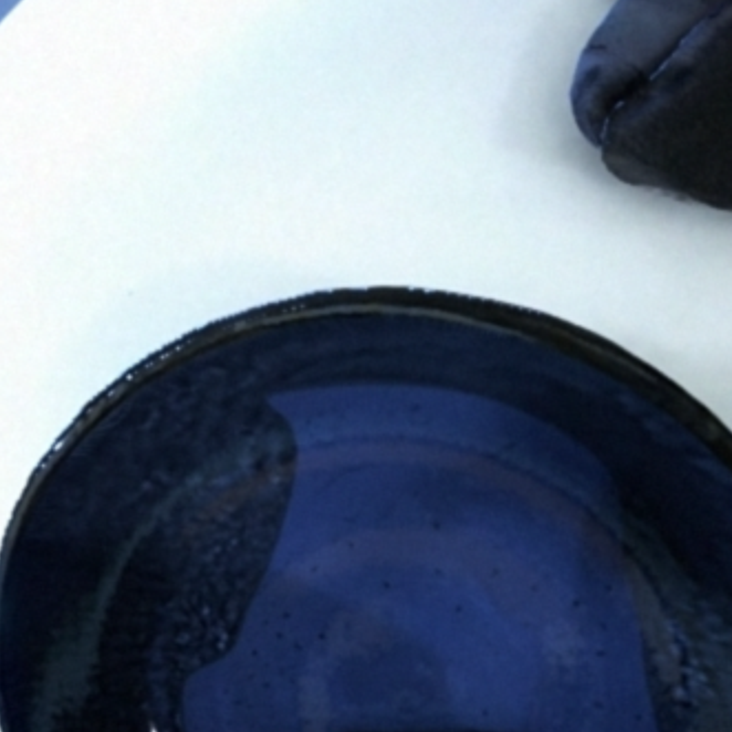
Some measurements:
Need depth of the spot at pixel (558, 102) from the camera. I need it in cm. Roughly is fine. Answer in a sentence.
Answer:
The z-distance from the camera to the spot at pixel (558, 102) is 16 centimeters.
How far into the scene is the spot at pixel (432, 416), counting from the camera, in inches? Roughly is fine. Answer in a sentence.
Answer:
Looking through the camera, the spot at pixel (432, 416) is about 5 inches away.
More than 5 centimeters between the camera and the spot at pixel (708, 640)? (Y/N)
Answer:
Y
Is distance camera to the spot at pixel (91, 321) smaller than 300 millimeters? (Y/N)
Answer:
Y
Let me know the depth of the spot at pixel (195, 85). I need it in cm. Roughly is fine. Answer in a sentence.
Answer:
The range from the camera to the spot at pixel (195, 85) is 19 centimeters.
